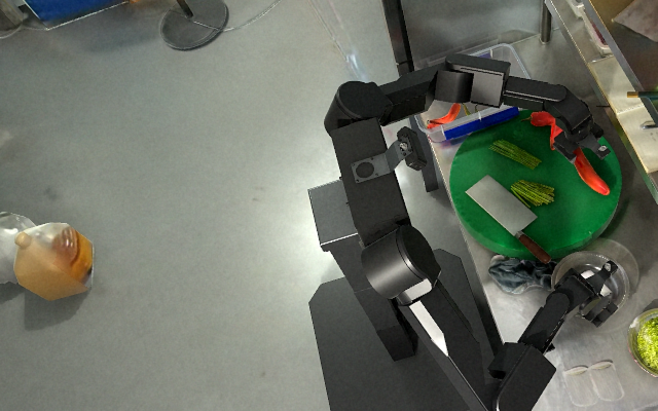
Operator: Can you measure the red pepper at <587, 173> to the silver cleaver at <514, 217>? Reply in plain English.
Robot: Estimated: 0.7 ft.
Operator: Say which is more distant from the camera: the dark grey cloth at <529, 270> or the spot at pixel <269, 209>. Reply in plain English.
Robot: The spot at pixel <269, 209> is the farther one.
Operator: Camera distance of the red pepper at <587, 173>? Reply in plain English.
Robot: 5.8 ft from the camera.
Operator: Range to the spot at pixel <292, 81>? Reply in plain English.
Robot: Around 11.1 ft.
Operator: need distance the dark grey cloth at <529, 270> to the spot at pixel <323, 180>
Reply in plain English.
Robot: About 4.7 ft, straight-line.
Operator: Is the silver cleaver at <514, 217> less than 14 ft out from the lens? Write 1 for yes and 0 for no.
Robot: 1
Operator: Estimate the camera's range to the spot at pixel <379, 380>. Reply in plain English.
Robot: That's 7.5 ft.
